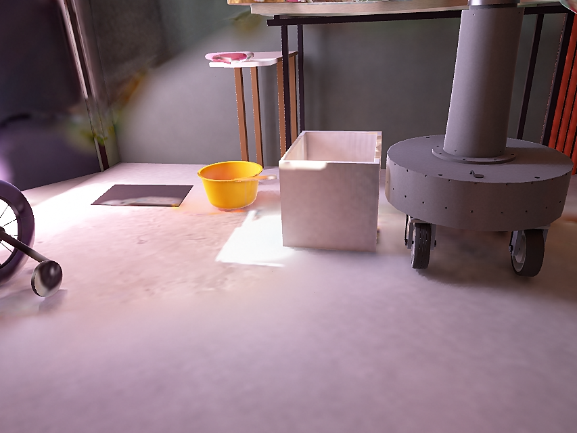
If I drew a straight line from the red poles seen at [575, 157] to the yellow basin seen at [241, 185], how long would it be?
161 centimeters
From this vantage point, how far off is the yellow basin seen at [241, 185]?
186 centimeters
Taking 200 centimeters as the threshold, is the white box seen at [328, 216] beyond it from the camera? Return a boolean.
false
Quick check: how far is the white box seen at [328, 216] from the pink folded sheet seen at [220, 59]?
71 centimeters
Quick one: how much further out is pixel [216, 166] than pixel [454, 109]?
71 centimeters
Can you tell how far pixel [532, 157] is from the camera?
136 centimeters
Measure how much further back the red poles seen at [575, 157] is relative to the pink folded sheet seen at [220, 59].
49 centimeters
